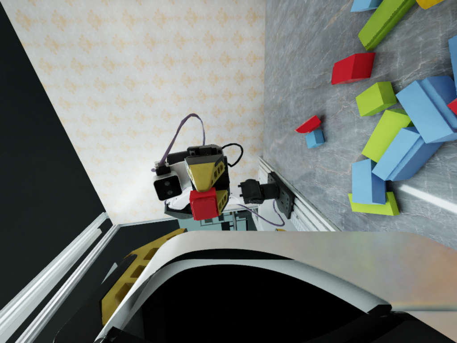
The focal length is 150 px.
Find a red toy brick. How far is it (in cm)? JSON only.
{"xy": [364, 61], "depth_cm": 21.4}
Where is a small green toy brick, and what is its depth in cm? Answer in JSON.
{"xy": [372, 98], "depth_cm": 20.1}
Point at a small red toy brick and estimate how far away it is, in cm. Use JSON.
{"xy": [205, 205], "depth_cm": 17.1}
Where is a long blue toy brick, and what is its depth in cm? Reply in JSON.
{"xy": [406, 145], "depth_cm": 16.5}
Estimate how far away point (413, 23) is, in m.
0.17
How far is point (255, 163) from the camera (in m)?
0.87
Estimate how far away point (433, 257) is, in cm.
1.5
